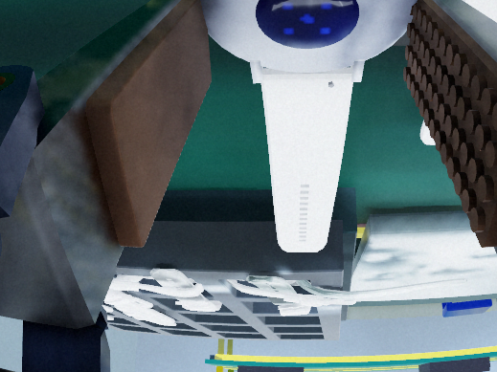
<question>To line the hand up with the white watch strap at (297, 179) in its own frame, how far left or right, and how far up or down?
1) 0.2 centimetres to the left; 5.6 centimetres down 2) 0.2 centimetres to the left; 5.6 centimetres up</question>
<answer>1</answer>
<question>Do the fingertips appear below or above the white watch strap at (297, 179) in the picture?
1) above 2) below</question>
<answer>1</answer>
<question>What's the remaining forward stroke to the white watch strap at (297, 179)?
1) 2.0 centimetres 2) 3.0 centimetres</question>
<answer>2</answer>
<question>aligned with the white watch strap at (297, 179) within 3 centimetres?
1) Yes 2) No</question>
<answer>2</answer>
